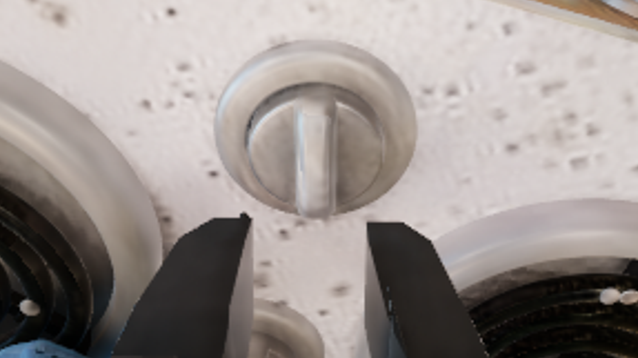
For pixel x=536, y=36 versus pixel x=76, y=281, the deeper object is pixel x=76, y=281.
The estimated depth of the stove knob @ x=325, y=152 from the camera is 137 mm.
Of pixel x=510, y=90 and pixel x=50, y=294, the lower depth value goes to pixel x=510, y=90.
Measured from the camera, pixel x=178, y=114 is 154 mm away.
